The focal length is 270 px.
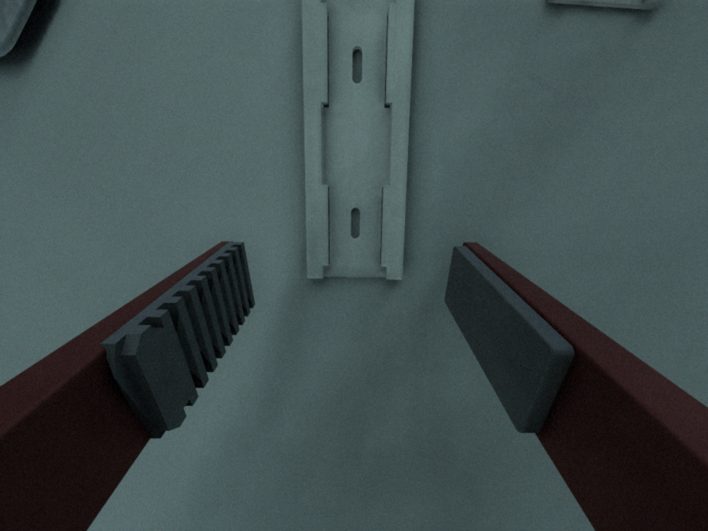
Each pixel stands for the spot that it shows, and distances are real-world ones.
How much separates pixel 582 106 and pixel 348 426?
0.17m

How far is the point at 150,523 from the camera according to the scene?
0.14 metres

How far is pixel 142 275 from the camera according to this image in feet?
0.40

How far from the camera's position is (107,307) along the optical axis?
124 mm

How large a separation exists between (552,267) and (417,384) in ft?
0.27

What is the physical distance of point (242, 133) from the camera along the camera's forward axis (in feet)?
0.36

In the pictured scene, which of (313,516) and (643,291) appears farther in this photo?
(313,516)

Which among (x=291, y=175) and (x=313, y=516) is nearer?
(x=291, y=175)

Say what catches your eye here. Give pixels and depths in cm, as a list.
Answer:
- white slotted plate (352, 169): 10.9 cm

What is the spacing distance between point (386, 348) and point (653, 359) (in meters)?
0.12

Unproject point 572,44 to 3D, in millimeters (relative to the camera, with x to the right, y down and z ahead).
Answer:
(85, -85, 103)

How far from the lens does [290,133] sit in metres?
0.11

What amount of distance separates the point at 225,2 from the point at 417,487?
23.4cm

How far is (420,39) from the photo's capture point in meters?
0.10

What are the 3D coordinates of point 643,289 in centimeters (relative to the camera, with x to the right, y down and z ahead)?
(12.9, 1.1, 11.9)

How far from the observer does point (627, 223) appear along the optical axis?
11.4cm

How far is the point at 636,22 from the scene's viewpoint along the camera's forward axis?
101 millimetres
